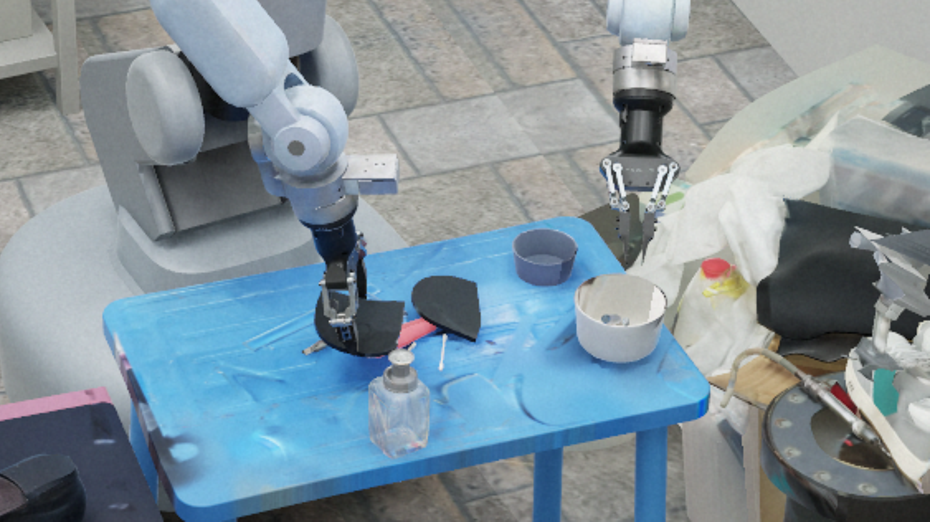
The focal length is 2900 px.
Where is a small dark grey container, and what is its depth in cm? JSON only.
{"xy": [539, 253], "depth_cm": 357.5}
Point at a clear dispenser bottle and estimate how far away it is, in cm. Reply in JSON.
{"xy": [410, 413], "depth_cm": 320.5}
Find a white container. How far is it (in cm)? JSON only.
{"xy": [600, 341], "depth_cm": 336.4}
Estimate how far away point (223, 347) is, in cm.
340.5
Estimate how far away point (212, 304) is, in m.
3.477
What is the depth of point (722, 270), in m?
3.999
